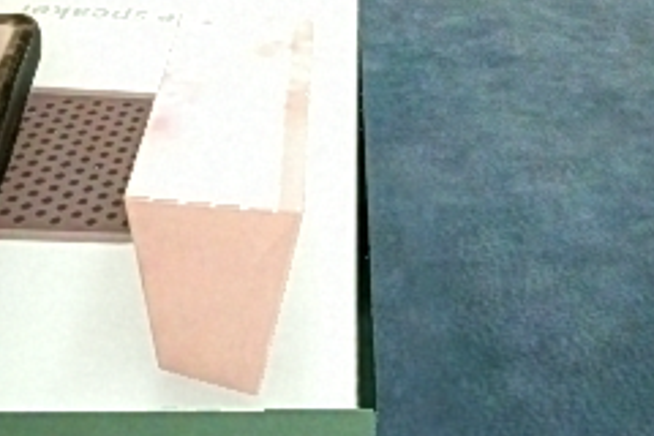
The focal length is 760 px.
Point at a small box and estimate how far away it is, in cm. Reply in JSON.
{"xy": [213, 167], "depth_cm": 11.1}
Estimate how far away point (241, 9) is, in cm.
23.0
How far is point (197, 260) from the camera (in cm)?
11.1
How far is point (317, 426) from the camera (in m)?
0.128
